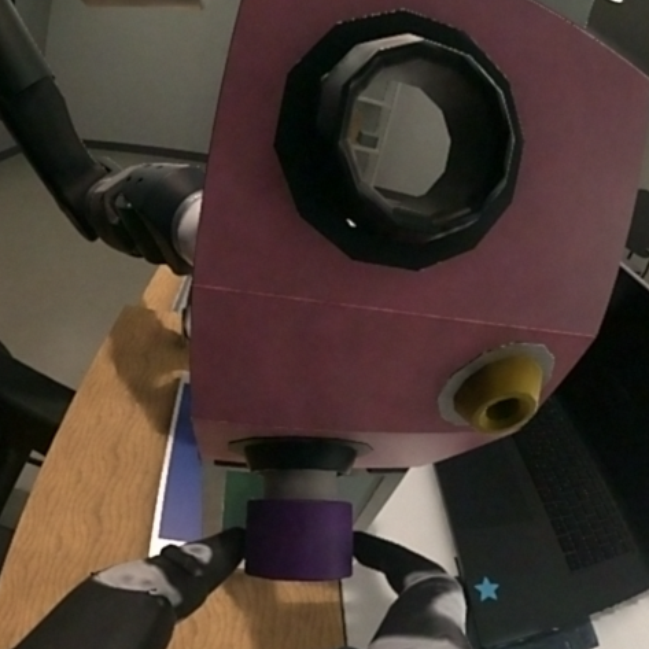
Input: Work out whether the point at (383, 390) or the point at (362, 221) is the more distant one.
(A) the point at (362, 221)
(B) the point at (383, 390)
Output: (B)
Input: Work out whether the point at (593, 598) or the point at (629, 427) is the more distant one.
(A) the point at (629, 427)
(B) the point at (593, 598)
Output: (A)
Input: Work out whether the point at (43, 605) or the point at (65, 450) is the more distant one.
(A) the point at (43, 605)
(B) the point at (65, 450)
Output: (B)
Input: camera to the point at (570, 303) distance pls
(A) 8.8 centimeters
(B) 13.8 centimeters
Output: (A)
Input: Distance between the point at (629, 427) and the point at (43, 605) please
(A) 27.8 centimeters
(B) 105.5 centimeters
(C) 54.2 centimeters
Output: (C)
